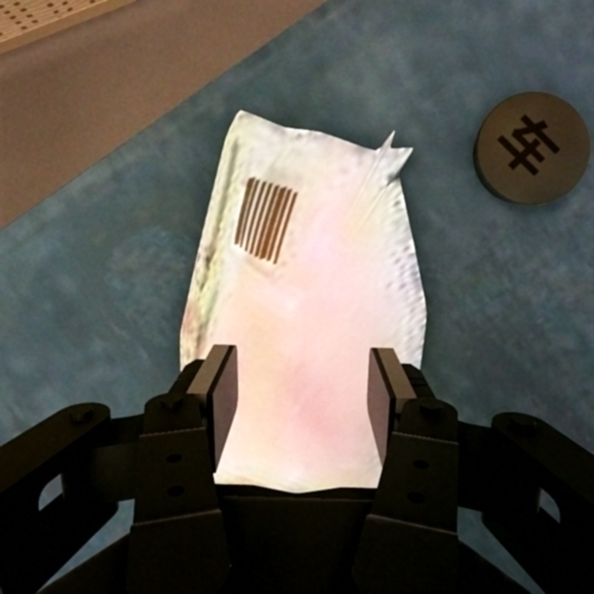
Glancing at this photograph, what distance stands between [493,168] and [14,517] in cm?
22.8

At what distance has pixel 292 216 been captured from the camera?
0.230 m

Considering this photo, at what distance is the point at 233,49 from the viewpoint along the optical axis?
3.260 feet

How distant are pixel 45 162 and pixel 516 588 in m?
1.116

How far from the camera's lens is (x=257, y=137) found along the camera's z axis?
0.782 feet

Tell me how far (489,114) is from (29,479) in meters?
0.234

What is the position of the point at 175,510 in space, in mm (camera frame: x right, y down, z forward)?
(-18, 31, 73)

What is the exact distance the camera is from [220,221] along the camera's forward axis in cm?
23.4

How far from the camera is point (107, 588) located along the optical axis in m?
0.067

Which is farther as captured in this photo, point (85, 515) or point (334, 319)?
point (334, 319)

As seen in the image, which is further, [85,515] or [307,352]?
[307,352]

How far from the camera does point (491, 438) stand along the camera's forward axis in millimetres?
108

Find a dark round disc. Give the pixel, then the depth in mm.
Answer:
(543, 159), 236 mm

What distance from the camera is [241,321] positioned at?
0.226m

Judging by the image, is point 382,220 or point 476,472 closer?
point 476,472

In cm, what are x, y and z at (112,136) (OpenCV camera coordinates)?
(-36.4, -31.7, 99.9)

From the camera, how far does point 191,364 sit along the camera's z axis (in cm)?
14.9

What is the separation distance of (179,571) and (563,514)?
0.068 meters
